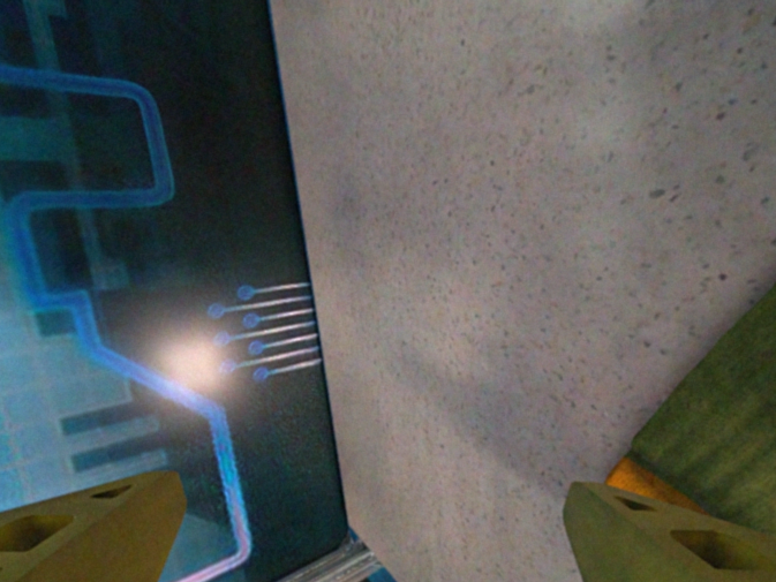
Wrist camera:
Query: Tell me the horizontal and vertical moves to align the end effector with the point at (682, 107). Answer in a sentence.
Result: That's 116 mm right and 94 mm up.
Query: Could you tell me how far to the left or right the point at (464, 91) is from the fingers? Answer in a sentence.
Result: My estimate is 52 mm right.
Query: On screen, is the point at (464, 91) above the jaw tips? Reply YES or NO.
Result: YES.
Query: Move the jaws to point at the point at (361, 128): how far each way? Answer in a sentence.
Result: Move 16 mm left and 104 mm up to align with the point at (361, 128).
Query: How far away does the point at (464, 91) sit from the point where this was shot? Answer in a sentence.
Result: It's about 226 mm away.
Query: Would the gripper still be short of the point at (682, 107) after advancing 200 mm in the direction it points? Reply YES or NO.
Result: NO
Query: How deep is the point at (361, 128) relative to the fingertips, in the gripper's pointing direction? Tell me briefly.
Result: Roughly 308 mm ahead of the tips.
